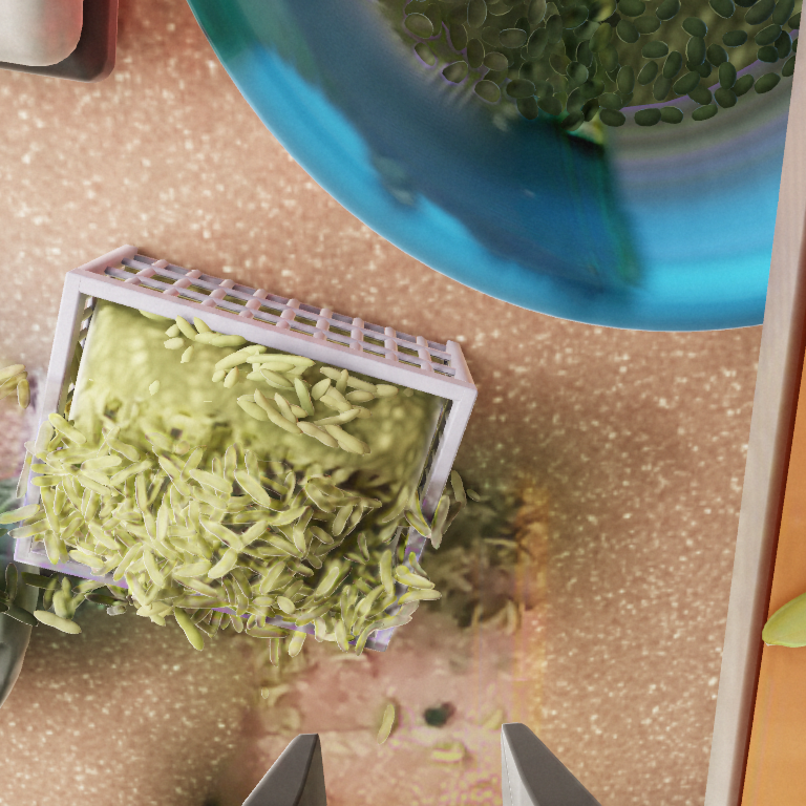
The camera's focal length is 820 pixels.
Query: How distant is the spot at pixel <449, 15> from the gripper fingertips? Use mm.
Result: 364 mm.
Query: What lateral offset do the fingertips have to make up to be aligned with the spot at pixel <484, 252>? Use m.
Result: Right: 0.036 m.
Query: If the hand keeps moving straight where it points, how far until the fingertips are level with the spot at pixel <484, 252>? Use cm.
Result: 22.9 cm.
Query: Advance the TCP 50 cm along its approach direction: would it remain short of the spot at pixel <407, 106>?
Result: No.
